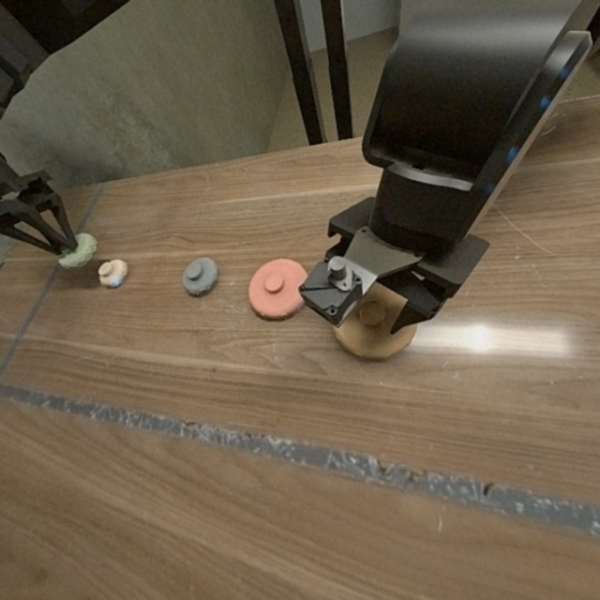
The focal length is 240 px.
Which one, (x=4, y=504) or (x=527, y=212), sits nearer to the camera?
(x=527, y=212)

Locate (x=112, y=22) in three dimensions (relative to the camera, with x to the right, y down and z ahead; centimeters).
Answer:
(-63.5, -93.9, 80.6)

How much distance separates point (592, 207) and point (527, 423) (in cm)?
24.5

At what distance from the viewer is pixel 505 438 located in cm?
20.8

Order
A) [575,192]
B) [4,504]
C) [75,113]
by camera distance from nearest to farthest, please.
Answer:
[575,192] < [4,504] < [75,113]

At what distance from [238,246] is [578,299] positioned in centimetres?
40.9

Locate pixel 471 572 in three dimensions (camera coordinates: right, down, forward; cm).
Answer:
(13.2, 21.1, 18.5)

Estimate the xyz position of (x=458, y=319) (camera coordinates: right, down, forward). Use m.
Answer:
(0.169, 0.020, 0.254)

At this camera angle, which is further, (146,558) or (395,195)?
(146,558)

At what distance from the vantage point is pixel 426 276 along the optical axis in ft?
0.497

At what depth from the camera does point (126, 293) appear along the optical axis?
1.364 feet

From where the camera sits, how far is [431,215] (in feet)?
0.434

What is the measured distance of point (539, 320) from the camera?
234 mm

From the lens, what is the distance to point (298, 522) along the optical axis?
0.743 feet

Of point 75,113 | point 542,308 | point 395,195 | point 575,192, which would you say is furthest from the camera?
point 75,113

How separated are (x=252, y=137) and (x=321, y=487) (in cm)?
198.7

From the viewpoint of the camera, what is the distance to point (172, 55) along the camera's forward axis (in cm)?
103.7

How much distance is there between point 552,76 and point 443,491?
0.277 meters

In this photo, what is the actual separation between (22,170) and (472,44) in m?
0.972

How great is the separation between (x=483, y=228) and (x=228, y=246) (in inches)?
13.85

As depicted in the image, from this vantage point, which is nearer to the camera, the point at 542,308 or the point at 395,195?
the point at 395,195

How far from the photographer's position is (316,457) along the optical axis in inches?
9.56

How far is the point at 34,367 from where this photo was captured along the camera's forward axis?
0.410 metres
